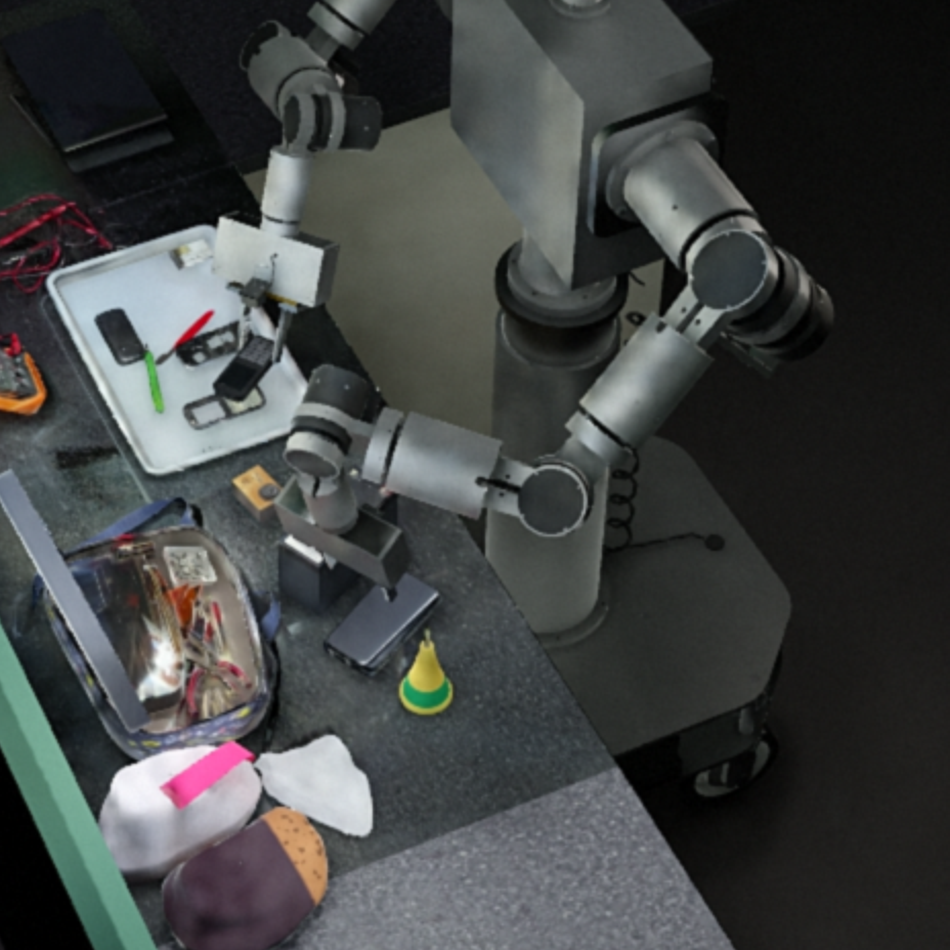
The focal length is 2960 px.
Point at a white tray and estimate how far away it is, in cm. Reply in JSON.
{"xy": [105, 285], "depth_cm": 390.4}
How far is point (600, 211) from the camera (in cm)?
331.9
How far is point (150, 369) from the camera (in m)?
3.782
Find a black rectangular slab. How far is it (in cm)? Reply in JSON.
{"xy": [62, 66], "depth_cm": 417.9}
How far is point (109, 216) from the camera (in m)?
3.996
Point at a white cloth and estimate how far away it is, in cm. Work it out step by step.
Location: (314, 789)
Edge pixels: (272, 753), (370, 798)
Span in the image = √((370 - 272)² + (798 - 753)²) = 108 px
Physical span ≈ 12.3 cm
Distance = focal length · physical span / span in the image = 2960 · 12.3 / 108 = 337.1 cm
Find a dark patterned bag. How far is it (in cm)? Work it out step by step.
Location: (125, 727)
Edge pixels: (59, 642), (221, 544)
Span in the image = √((221 - 59)² + (642 - 544)²) = 189 px
Physical span ≈ 22.7 cm
Distance = focal length · physical span / span in the image = 2960 · 22.7 / 189 = 355.5 cm
